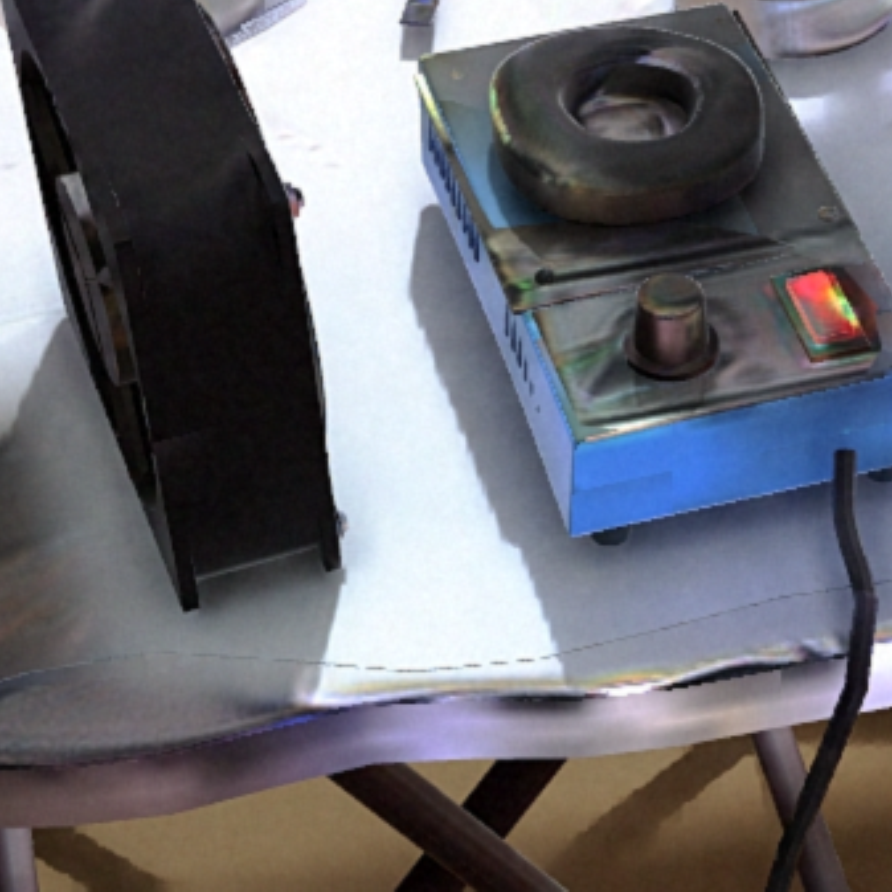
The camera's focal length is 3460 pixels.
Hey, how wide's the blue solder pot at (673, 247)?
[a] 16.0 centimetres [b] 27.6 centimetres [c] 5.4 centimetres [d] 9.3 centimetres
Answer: d
